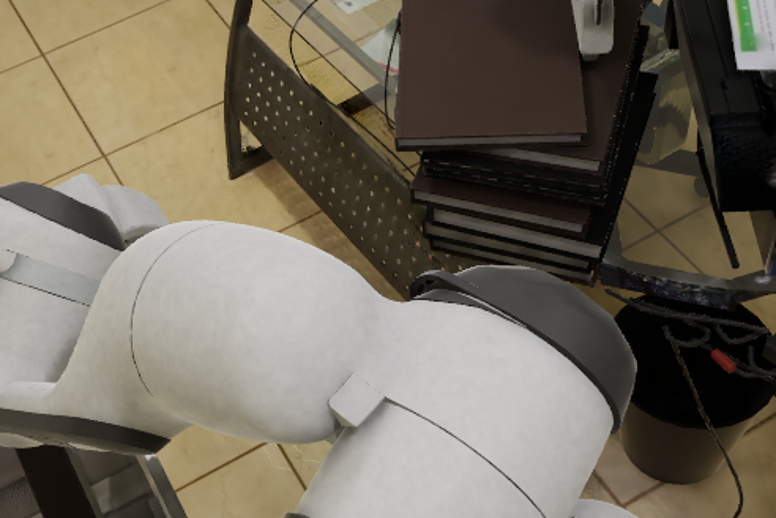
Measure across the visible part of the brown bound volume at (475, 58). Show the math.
Actual size ~ 21.2 cm
Edges: (399, 60), (578, 56)
Size in the image = sqrt((578 - 399)**2 + (60 - 56)**2) = 179 px
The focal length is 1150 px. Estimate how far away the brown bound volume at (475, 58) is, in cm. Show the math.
Depth = focal length * actual size / size in the image = 1150 * 21.2 / 179 = 136.2 cm
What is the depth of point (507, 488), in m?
0.50
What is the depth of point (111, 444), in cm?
65.7
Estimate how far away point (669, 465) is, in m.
1.98
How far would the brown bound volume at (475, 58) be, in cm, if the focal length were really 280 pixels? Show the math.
Depth = focal length * actual size / size in the image = 280 * 21.2 / 179 = 33.2 cm
